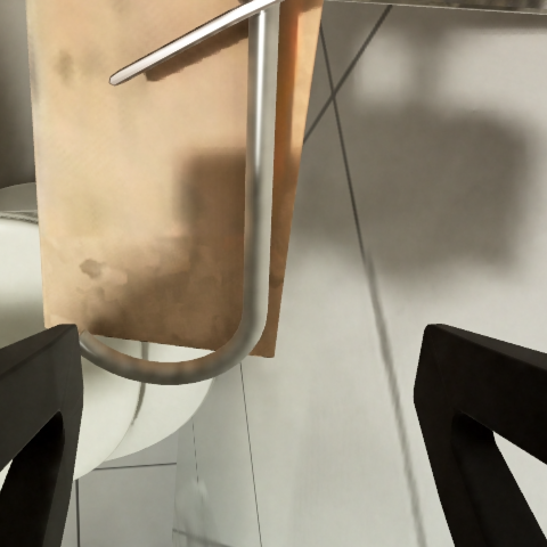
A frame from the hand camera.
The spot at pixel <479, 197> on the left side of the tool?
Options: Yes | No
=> No
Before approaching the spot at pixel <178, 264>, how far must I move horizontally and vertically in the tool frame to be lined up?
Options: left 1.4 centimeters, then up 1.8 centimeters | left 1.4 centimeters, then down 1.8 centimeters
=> left 1.4 centimeters, then down 1.8 centimeters
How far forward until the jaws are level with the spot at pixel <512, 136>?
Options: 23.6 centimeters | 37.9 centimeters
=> 23.6 centimeters
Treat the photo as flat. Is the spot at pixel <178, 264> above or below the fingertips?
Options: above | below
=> above
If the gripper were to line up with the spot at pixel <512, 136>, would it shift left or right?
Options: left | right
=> right
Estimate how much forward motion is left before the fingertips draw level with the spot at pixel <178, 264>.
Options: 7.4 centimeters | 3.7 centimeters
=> 7.4 centimeters
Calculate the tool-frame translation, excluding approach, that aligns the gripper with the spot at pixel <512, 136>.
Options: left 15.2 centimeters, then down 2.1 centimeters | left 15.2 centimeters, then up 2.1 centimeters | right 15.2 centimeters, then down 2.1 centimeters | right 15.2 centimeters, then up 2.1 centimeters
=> right 15.2 centimeters, then down 2.1 centimeters
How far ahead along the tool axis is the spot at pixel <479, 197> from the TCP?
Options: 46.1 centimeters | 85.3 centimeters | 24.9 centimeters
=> 24.9 centimeters
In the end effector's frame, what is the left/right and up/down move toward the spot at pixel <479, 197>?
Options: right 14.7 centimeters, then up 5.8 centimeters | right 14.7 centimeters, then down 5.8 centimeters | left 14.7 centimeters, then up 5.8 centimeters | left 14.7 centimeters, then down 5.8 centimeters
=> right 14.7 centimeters, then down 5.8 centimeters
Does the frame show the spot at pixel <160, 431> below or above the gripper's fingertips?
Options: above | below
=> below
